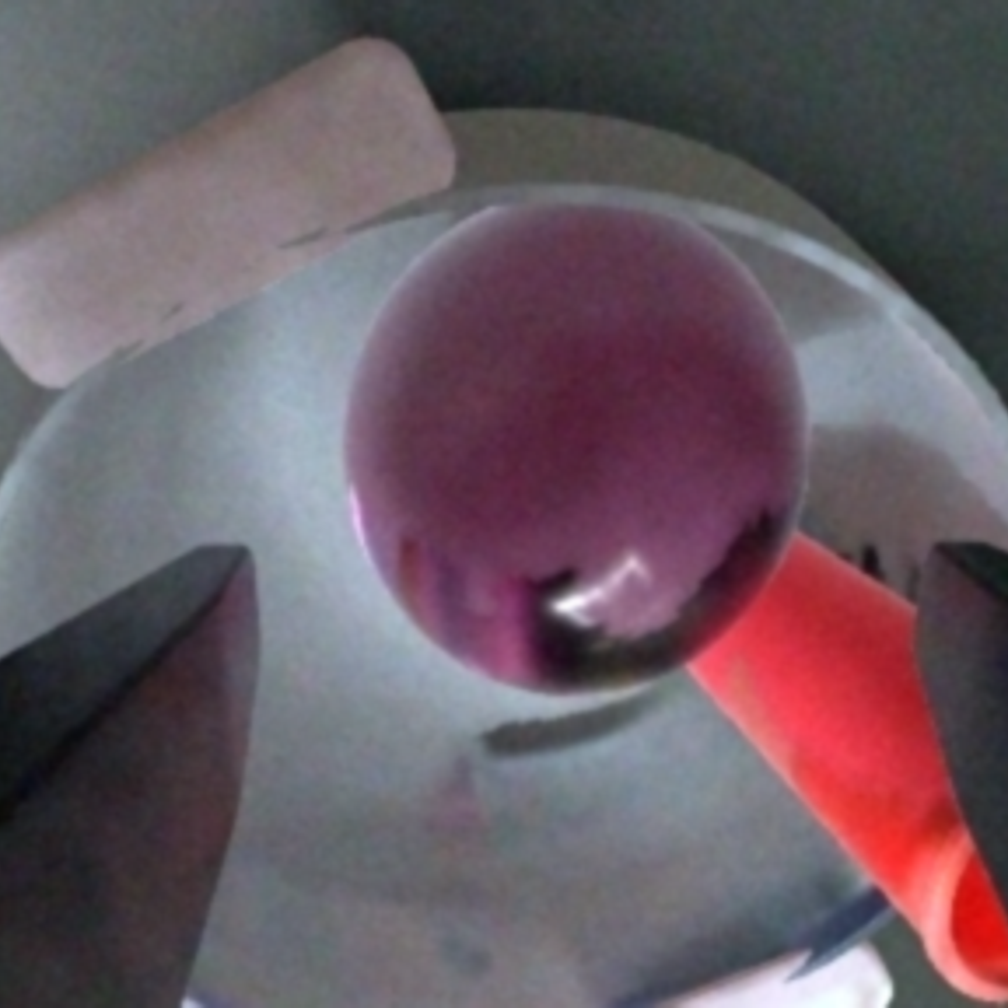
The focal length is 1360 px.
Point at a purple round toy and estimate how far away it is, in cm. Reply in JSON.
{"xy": [491, 404], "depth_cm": 11.7}
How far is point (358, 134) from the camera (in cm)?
11.4
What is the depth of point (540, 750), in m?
0.21
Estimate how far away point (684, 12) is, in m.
0.16
